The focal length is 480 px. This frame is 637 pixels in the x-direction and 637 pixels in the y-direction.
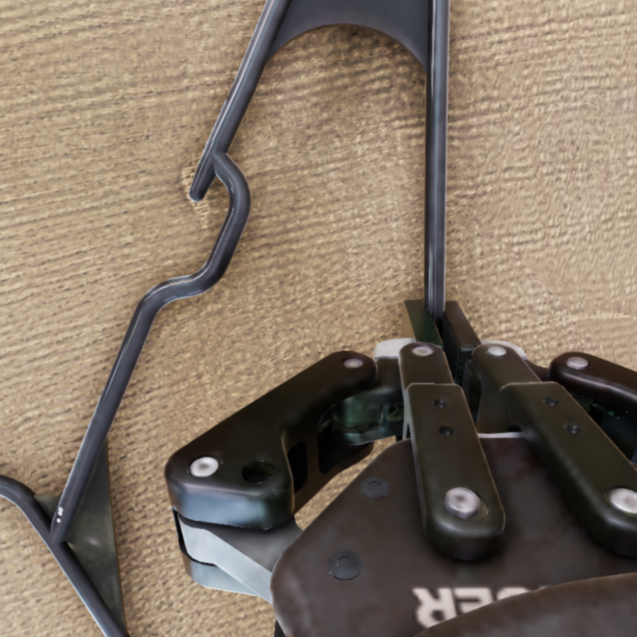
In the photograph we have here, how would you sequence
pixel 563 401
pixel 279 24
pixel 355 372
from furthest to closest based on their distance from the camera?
pixel 279 24 → pixel 355 372 → pixel 563 401

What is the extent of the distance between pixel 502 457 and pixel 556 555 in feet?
0.074

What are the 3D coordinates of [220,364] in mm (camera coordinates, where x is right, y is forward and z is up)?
(-36, 179, -17)

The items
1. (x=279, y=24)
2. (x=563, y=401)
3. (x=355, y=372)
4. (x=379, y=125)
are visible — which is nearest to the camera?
(x=563, y=401)

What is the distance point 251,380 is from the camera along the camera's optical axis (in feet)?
0.590

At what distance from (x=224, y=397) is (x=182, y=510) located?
96 millimetres

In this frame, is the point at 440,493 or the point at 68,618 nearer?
the point at 440,493

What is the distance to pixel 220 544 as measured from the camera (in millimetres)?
83

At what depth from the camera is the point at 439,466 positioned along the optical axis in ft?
0.258

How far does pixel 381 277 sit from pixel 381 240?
13mm

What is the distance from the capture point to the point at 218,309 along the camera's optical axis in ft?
0.583

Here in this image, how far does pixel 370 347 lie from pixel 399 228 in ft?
0.146

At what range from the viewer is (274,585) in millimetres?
69

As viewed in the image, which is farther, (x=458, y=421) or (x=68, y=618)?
(x=68, y=618)

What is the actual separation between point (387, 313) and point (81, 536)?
13.4 centimetres

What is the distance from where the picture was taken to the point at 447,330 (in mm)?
149

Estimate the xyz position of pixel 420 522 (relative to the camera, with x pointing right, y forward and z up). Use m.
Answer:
(0.017, 0.076, -0.033)

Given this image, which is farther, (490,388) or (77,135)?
(77,135)

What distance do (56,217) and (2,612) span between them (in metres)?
0.152

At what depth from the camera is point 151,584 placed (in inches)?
7.24

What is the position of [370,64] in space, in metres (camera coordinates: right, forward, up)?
(0.018, 0.171, 0.086)

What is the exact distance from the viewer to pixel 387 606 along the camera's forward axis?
62 mm

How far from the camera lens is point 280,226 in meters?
0.177
